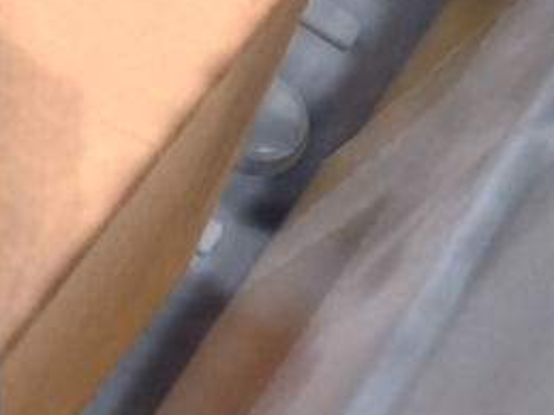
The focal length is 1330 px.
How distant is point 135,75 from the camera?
214 mm

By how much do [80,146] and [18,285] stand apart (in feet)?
0.081

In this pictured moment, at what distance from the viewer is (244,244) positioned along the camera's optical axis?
477 mm

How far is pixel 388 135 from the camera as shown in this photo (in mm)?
381

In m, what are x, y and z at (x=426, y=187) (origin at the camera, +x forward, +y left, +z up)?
(0.280, -0.030, 0.004)

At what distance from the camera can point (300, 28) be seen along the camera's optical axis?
0.505 m

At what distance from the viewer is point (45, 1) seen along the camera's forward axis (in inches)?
8.52

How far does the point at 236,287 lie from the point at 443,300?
25.0cm

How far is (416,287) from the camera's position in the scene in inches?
9.03

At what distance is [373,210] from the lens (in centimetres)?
32.1

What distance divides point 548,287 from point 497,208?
4.6 centimetres

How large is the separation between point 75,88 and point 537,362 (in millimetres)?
86

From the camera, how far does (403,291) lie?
0.236 m

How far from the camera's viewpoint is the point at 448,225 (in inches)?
9.38

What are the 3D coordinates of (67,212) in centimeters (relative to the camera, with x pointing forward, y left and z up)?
(20.5, 3.3, -0.1)

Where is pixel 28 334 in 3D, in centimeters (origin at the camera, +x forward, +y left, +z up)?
(20.7, 3.9, -2.0)
